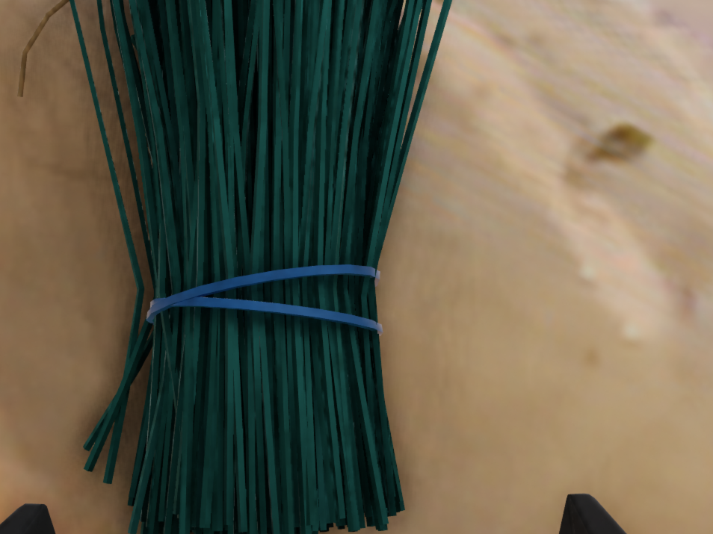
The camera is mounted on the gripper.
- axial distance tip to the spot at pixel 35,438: 36 millimetres
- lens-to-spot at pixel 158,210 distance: 142 millimetres
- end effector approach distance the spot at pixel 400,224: 78 millimetres
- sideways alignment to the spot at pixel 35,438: 53 millimetres left
